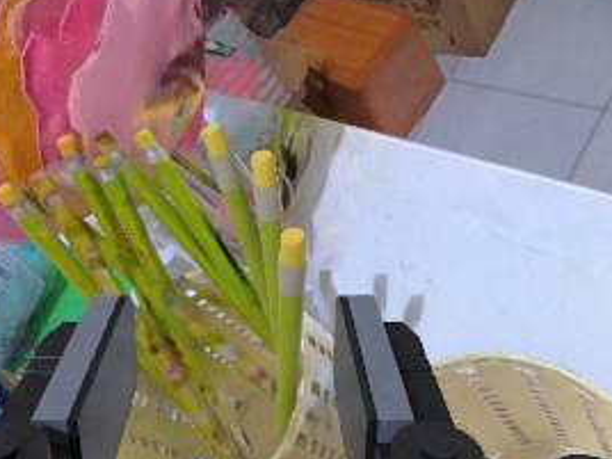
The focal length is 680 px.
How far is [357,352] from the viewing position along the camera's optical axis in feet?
0.365

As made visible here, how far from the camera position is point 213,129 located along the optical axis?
0.196m

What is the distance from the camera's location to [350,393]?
0.114 m

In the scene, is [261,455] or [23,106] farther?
[261,455]

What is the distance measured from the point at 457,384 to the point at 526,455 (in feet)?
0.259

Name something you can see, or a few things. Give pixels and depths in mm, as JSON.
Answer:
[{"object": "yellow-green stick", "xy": [291, 307], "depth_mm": 181}]

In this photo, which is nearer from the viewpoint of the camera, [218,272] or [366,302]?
[366,302]

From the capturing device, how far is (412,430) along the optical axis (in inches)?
3.70

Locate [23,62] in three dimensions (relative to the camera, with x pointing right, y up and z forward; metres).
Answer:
(-0.090, 0.053, 0.207)

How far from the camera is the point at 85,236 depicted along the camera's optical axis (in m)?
0.226

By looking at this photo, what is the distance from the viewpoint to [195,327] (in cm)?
24.7

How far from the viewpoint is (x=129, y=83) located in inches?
9.47

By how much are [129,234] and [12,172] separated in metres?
0.049

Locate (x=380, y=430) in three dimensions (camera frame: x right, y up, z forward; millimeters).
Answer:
(10, -28, 98)

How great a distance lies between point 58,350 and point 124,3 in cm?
14.6

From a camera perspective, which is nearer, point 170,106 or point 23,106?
point 23,106

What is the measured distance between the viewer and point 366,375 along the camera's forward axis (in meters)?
0.106

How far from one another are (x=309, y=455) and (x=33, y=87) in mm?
148
